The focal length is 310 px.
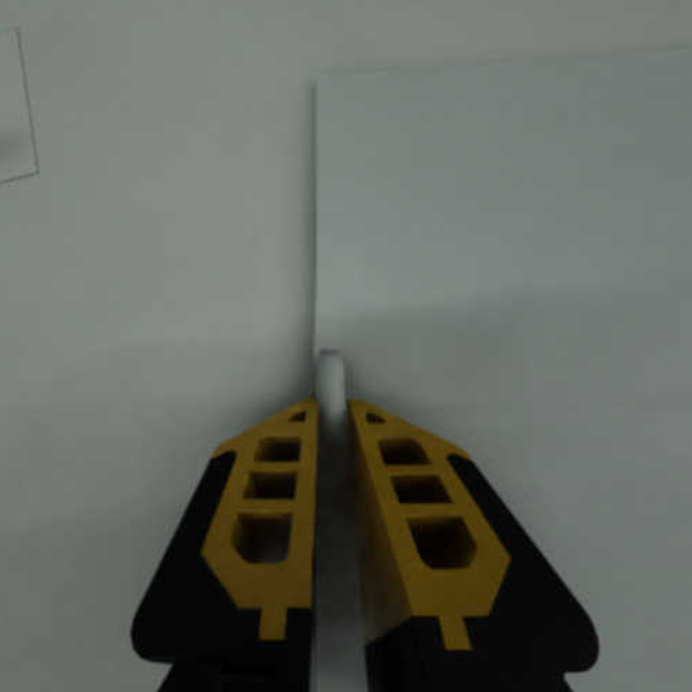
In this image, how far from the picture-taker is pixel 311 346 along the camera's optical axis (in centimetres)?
11.3

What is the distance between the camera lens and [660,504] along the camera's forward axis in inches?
4.45

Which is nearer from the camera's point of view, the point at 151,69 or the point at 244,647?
the point at 244,647

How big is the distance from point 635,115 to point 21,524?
269 millimetres

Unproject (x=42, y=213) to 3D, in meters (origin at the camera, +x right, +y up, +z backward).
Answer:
(-0.125, 0.054, -0.110)

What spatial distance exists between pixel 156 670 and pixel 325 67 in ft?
0.768

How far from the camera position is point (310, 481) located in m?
0.067

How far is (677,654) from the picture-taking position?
110 millimetres

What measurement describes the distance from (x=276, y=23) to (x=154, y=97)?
0.183 feet

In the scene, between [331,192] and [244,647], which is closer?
[244,647]

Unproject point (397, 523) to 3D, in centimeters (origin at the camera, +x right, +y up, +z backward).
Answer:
(0.8, -3.3, -6.0)

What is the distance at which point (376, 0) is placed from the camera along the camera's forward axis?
120 millimetres

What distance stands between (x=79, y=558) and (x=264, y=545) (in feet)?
0.309

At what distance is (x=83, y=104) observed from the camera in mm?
112

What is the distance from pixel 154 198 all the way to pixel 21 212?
5.7 centimetres

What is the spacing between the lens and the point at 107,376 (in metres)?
0.108

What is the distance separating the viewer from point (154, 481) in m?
0.108

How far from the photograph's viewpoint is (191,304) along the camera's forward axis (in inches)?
4.38

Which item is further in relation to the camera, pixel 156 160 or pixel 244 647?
pixel 156 160

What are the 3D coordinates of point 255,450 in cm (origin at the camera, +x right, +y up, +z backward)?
(-2.4, -2.6, -7.4)

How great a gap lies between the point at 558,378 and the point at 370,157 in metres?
0.100
